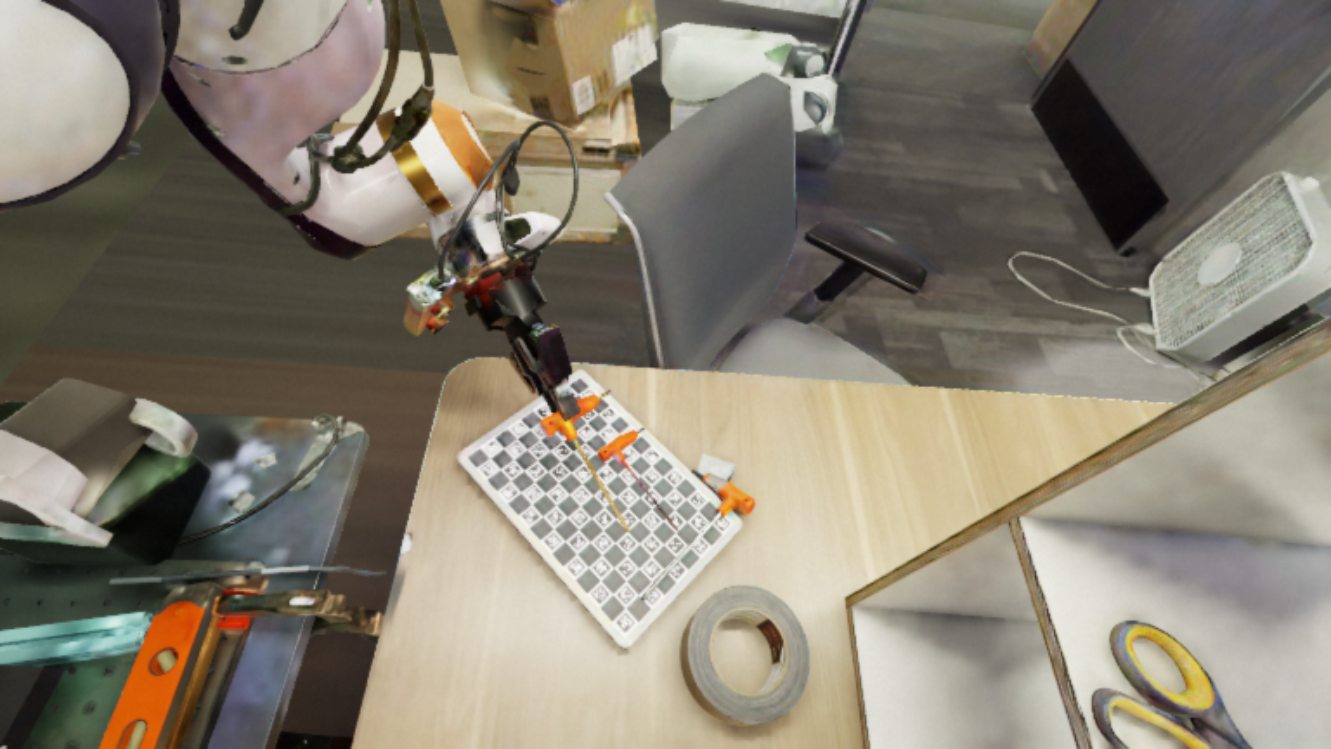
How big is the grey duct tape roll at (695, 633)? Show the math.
True size ≈ 13.4 cm
Edges: (686, 685), (802, 627)
Size in pixels = √((802 - 686)² + (685 - 627)²) = 130 px
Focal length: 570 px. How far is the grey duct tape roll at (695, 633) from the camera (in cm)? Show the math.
Distance from the camera = focal length · true size / size in pixels = 570 · 13.4 / 130 = 58.8 cm
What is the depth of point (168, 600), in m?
0.462
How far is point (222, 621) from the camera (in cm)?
48.0
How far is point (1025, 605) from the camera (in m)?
0.611
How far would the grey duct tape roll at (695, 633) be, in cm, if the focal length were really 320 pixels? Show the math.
Distance from the camera = focal length · true size / size in pixels = 320 · 13.4 / 130 = 33.0 cm
